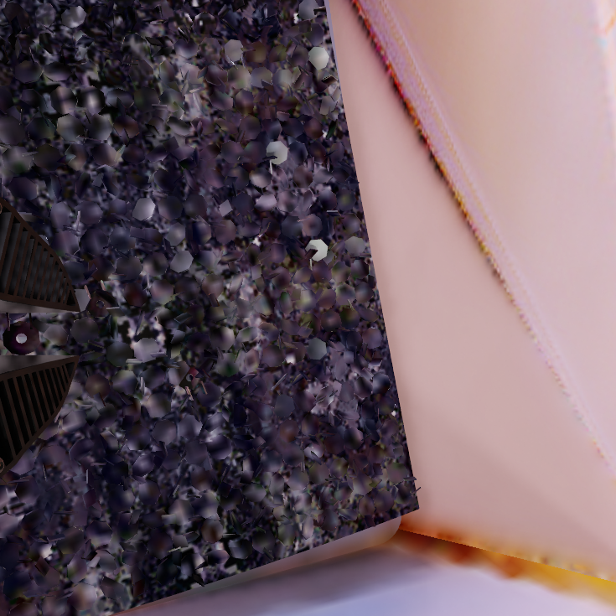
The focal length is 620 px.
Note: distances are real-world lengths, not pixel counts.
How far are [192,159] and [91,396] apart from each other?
0.10 meters

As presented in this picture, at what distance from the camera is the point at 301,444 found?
0.26 metres

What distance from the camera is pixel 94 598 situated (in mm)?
224

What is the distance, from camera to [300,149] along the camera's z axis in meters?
0.28

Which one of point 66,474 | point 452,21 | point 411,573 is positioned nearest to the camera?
point 66,474

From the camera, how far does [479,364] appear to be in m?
0.26

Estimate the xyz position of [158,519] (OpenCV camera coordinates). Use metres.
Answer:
(-0.057, 0.081, 0.235)

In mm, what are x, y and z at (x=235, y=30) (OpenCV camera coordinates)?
(-31, -119, 273)

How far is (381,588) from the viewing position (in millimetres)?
256

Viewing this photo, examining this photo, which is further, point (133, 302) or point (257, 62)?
point (257, 62)

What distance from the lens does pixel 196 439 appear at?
0.25 meters

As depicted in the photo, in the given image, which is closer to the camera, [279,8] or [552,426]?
[552,426]

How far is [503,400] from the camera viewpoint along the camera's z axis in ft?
0.84

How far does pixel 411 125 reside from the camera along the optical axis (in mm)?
274

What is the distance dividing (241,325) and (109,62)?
0.11 m

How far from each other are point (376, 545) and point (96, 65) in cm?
25.3

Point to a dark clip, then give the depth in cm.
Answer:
[18,347], 18.2 cm

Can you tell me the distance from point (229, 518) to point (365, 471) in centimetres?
6.9
